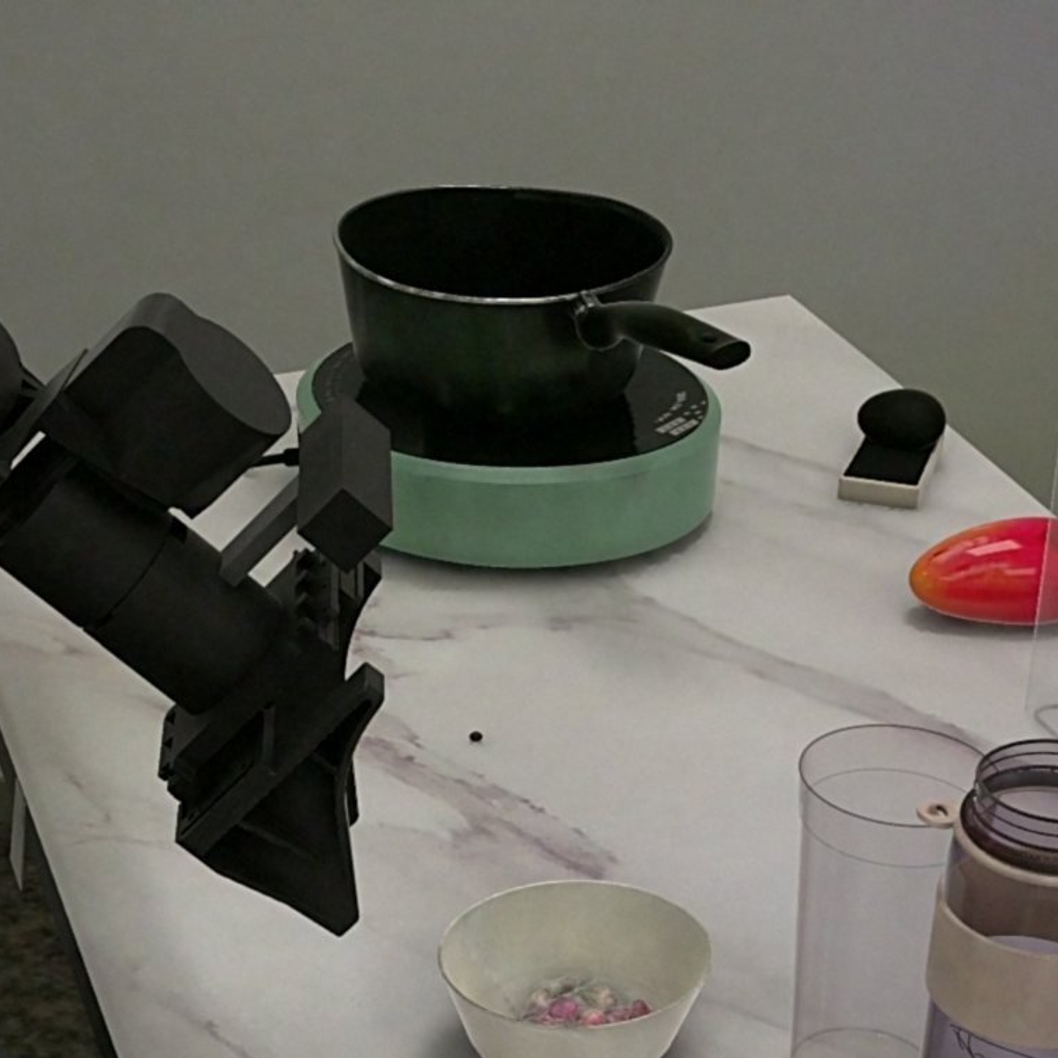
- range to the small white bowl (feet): 4
